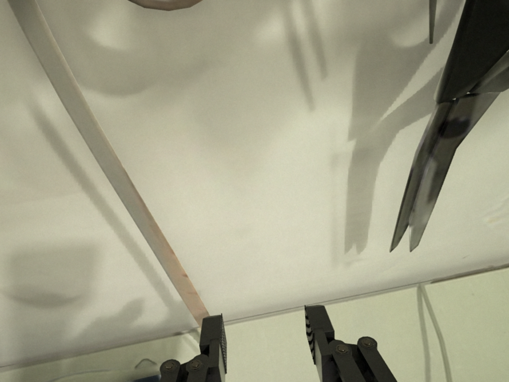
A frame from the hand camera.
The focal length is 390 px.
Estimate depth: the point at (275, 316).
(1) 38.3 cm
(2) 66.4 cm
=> (1) 38.3 cm
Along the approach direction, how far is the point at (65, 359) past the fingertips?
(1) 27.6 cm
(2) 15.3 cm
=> (2) 15.3 cm
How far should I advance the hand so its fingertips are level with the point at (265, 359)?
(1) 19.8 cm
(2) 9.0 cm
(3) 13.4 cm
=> (3) 13.4 cm
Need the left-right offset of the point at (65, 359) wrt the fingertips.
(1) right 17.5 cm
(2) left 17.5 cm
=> (2) left 17.5 cm
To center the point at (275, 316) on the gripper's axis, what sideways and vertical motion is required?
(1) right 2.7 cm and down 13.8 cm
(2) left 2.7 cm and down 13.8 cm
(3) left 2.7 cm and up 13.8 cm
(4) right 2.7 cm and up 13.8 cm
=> (1) right 2.7 cm and down 13.8 cm
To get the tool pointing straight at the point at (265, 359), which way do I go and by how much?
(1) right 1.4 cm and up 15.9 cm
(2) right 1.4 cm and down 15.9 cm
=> (2) right 1.4 cm and down 15.9 cm
